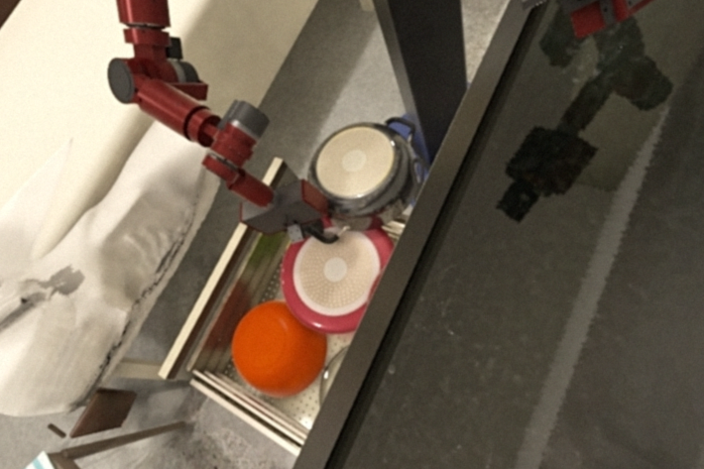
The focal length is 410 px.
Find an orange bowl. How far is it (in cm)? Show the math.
Position in the image: (259, 348)
Opposite edges: (240, 321), (314, 380)
Apparent size = √((314 − 240)² + (380 − 321)²) = 95 px
Actual size ≈ 20.6 cm
Depth = focal length × actual size ÷ apparent size = 410 × 20.6 ÷ 95 = 88.9 cm
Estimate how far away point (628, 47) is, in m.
0.53
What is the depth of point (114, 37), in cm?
122.5
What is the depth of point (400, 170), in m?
0.79
